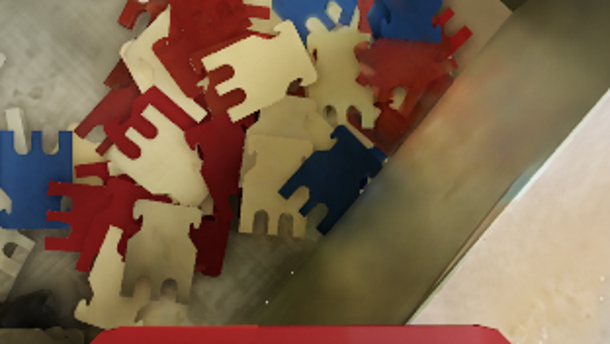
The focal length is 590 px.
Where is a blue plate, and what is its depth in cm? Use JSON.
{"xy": [28, 210], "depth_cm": 46.8}
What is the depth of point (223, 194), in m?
0.484
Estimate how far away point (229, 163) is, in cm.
48.2
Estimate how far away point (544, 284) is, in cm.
59.2
